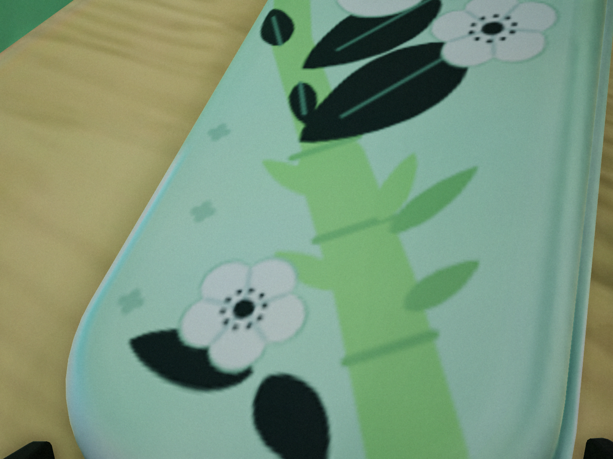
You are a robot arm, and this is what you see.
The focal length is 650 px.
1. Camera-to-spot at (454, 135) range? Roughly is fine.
about 0.10 metres
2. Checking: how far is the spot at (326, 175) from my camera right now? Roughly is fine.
about 0.10 metres
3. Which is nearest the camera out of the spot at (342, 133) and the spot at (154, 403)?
the spot at (154, 403)
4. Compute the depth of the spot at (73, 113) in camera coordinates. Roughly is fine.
about 0.18 metres
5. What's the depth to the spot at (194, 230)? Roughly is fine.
about 0.10 metres
